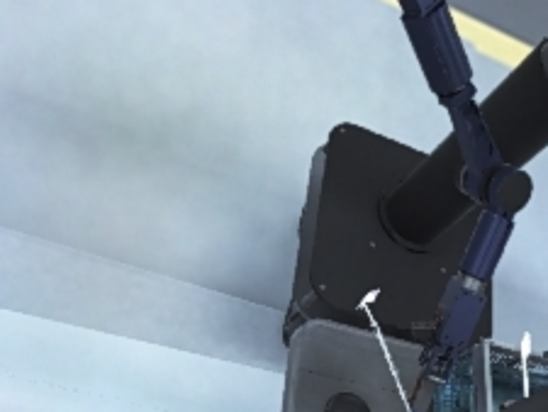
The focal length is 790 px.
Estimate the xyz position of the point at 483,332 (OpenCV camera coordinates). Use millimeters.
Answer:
(502, 303, 1832)

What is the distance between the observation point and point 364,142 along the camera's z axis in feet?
6.52

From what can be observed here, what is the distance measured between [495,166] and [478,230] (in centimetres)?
9.1

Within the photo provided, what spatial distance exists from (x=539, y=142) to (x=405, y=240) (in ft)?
1.50

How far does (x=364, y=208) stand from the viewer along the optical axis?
1879 millimetres

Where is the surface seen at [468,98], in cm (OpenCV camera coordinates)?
(25.7, -14.1, 102.0)

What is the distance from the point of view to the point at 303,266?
6.060ft

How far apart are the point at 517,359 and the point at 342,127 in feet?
2.93

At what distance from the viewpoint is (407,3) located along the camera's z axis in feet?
3.14

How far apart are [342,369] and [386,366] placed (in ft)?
0.27

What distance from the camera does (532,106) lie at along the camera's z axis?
57.24 inches

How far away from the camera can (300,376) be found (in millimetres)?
1201

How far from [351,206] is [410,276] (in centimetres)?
21.8

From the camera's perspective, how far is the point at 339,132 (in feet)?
6.46

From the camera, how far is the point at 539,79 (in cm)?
142.3

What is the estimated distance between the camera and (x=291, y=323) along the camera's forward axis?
2.02m

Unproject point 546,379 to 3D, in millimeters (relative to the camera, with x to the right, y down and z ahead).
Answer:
(464, 294, 1289)
